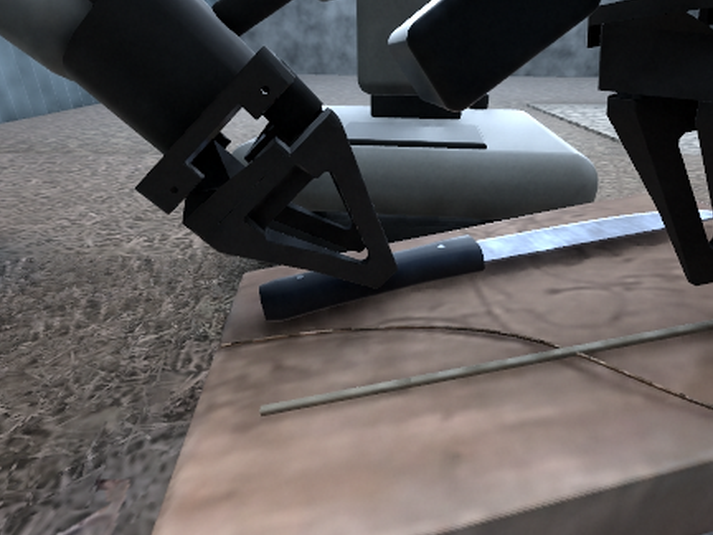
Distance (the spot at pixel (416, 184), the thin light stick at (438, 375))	0.397 m
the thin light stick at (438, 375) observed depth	0.156 m
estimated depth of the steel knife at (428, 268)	0.217 m
